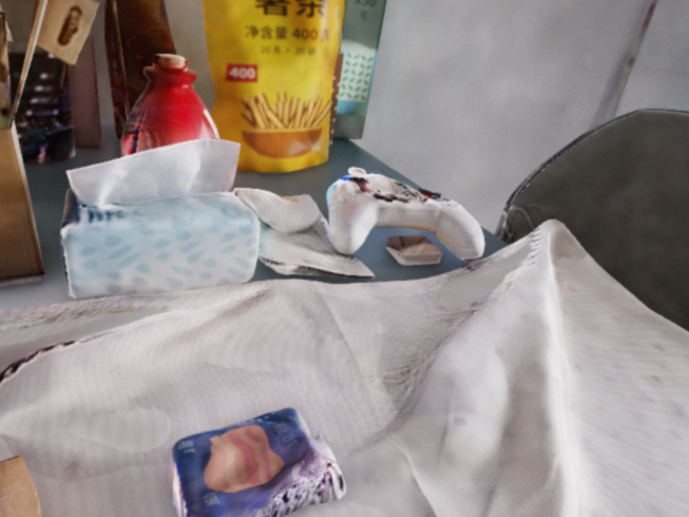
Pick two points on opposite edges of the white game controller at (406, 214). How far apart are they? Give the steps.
True size ~ 14.6 cm
Edge pixels: (328, 209), (474, 219)
Size in the image = sqrt((474 - 328)**2 + (219 - 209)**2) = 146 px
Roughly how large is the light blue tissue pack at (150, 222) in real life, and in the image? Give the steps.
True size ~ 13.3 cm
Edge pixels: (59, 238), (246, 206)
Size in the image = sqrt((246 - 59)**2 + (238 - 206)**2) = 190 px
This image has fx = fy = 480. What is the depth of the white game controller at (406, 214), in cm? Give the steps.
Depth = focal length * true size / size in the image = 480 * 14.6 / 146 = 48.0 cm
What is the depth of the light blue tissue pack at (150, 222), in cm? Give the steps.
Depth = focal length * true size / size in the image = 480 * 13.3 / 190 = 33.6 cm
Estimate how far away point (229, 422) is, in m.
0.27
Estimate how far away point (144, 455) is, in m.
0.24
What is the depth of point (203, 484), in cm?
21.7
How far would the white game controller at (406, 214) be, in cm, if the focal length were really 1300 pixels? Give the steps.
Depth = focal length * true size / size in the image = 1300 * 14.6 / 146 = 130.0 cm
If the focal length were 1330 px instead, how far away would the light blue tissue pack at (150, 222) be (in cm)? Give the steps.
Depth = focal length * true size / size in the image = 1330 * 13.3 / 190 = 93.1 cm
